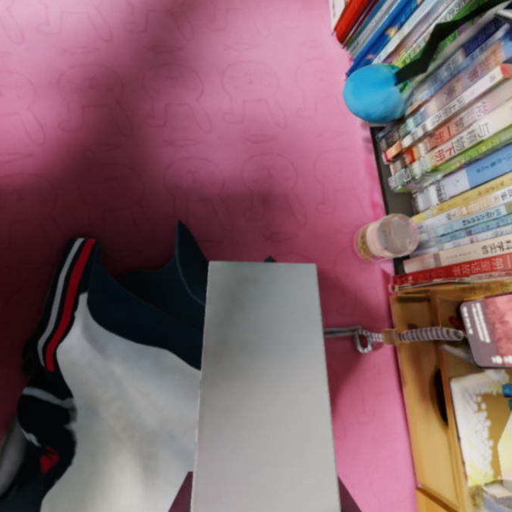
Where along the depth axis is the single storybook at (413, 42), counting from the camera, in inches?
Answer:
17.2
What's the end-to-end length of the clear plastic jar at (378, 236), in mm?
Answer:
80
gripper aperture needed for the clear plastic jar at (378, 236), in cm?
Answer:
4.8
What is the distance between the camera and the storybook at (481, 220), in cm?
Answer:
40.6
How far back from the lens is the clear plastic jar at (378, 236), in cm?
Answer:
46.8
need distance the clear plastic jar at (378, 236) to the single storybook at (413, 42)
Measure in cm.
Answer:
22.3
